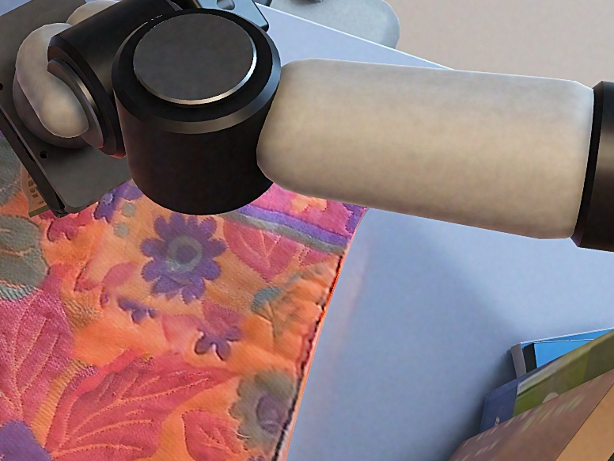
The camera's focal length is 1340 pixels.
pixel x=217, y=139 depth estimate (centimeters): 49.4
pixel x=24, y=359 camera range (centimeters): 78.4
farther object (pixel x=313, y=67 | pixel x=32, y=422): pixel x=32, y=422
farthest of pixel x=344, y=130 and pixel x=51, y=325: pixel x=51, y=325
